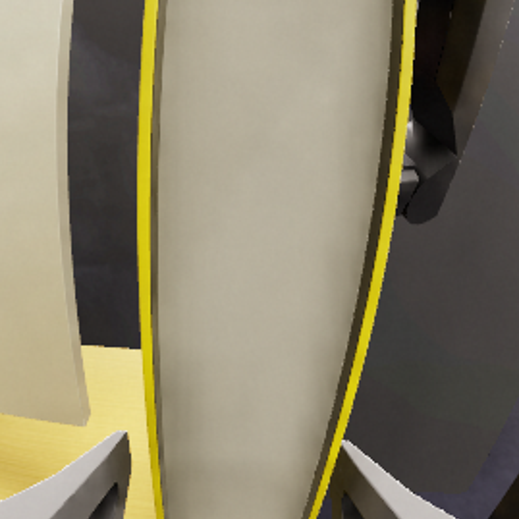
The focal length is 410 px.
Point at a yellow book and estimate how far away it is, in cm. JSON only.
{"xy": [234, 74], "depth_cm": 5.4}
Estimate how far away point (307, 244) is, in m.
0.066
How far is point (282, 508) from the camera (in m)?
0.095
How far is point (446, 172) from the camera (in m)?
0.440
